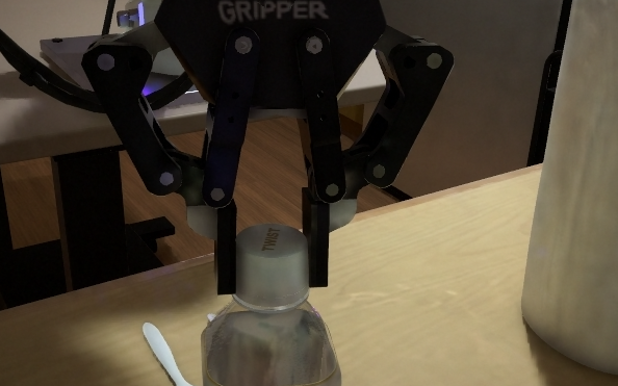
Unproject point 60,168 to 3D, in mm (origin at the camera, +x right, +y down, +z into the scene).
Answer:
(-306, -31, 920)

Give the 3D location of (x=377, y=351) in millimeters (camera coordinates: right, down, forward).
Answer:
(55, 127, 594)

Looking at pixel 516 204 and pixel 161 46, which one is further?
pixel 516 204

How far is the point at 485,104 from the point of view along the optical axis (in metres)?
2.127

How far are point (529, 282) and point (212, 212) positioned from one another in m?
0.416

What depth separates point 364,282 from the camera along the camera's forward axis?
686 millimetres

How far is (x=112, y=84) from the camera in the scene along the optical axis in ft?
0.849

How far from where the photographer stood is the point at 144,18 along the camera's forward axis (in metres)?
0.940

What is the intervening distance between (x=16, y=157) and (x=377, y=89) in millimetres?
481

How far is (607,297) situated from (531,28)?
151.3 cm

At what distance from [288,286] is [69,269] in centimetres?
76.6

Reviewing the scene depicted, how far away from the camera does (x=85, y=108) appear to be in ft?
1.292

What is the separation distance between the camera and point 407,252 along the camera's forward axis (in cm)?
74.0

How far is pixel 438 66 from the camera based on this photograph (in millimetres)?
278

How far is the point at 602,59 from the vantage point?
514 mm

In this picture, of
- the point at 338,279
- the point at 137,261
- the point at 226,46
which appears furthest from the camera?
the point at 137,261

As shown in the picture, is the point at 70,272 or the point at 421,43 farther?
the point at 70,272

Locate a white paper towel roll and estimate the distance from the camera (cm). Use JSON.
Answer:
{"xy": [613, 261], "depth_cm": 54.6}
